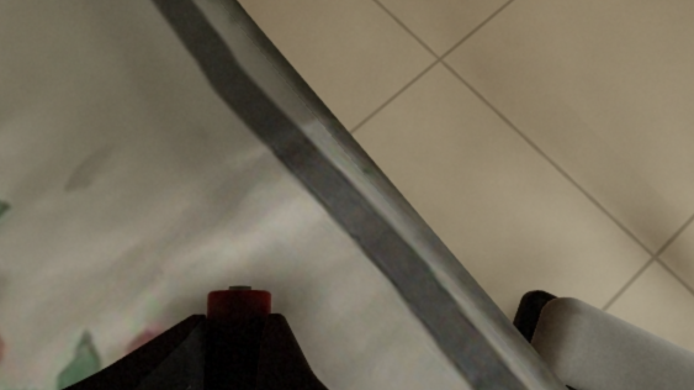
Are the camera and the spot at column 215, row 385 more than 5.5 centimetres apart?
Yes.
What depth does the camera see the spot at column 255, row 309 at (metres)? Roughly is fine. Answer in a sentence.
In camera coordinates, the spot at column 255, row 309 has a depth of 0.09 metres.
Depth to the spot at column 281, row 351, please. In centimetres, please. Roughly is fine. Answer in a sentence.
The distance from the camera to the spot at column 281, row 351 is 7 centimetres.
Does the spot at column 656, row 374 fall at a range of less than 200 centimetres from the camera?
Yes.
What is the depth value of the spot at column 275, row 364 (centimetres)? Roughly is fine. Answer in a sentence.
In this image, the depth of the spot at column 275, row 364 is roughly 6 centimetres.
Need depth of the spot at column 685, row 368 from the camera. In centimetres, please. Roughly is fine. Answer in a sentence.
Seen from the camera, the spot at column 685, row 368 lies at a depth of 74 centimetres.
